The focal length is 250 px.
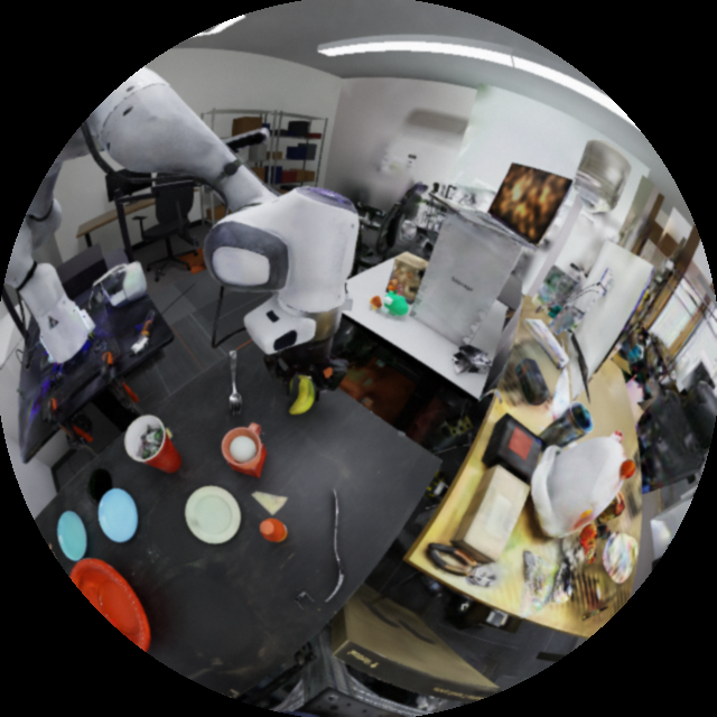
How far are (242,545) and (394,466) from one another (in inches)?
11.59

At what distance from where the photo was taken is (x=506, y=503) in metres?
0.322

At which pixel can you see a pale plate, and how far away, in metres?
(221,514), 0.299 metres

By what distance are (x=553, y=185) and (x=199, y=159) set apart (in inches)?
33.54

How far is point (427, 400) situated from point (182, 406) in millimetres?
813

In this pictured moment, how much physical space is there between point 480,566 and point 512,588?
10.3 centimetres

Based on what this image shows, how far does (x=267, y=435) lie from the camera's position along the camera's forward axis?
41.6 centimetres

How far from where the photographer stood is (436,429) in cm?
128.0

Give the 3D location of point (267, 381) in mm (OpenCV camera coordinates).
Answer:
(-190, 48, 494)

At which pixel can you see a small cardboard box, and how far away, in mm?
(486, 504), 320 mm

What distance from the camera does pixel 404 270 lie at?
3.007 feet

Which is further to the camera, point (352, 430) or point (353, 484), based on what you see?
point (352, 430)

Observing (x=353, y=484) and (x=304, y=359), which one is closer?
(x=304, y=359)

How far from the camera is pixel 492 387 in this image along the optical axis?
57.69 inches

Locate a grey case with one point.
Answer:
(482,273)

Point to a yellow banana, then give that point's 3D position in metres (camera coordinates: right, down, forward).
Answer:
[304, 404], at (-0.100, 0.085, 0.447)

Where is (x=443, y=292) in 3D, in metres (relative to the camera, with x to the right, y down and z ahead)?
(0.284, -0.220, 0.786)

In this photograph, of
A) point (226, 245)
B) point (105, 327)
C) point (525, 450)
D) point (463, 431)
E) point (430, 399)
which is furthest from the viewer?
point (463, 431)

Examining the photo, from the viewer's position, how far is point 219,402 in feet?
1.430

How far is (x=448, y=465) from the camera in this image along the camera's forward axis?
120.8 centimetres

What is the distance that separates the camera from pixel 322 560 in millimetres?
287
